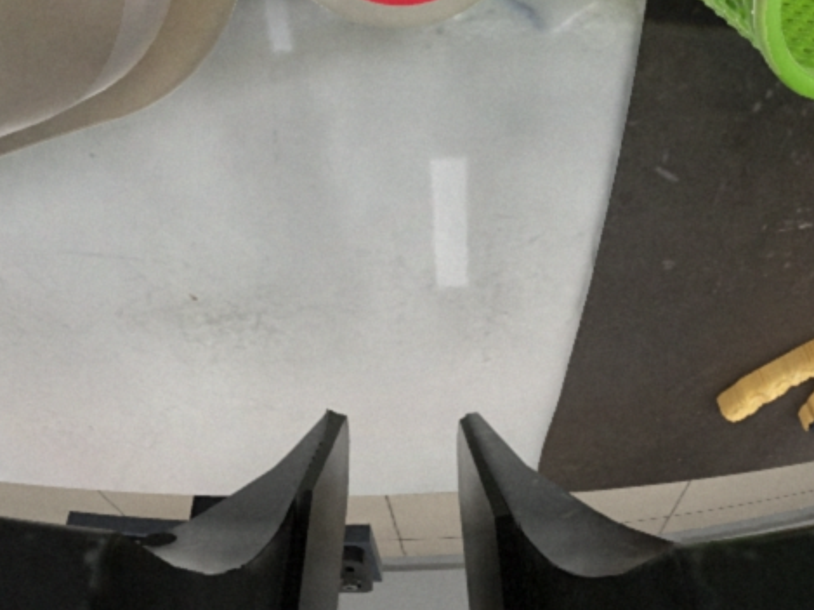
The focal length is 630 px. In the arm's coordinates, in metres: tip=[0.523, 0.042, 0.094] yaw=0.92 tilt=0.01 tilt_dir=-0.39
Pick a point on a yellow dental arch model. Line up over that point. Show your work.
Yellow dental arch model: at (804, 360)
Going straight down, the gripper lands at: (398, 226)
Offset right in the picture ≈ 0.165 m
Offset up in the picture ≈ -0.059 m
Picture right, in the arm's axes = (cos(yaw), sin(yaw)) = (cos(0.92), sin(0.92)) = (0.606, 0.796)
Picture up, in the arm's axes = (-sin(yaw), cos(yaw)) = (-0.796, 0.606)
Move = offset right × picture right + offset up × picture up = 0.165 × (0.606, 0.796) + (-0.059) × (-0.796, 0.606) = (0.147, 0.096) m
Goal = tip + move = (0.523, 0.042) + (0.147, 0.096) = (0.670, 0.138) m
Distance to move = √(0.147² + 0.096²) = 0.176 m
Lined up to begin with (within 0.02 m)? 0.176 ≥ 0.02, so no
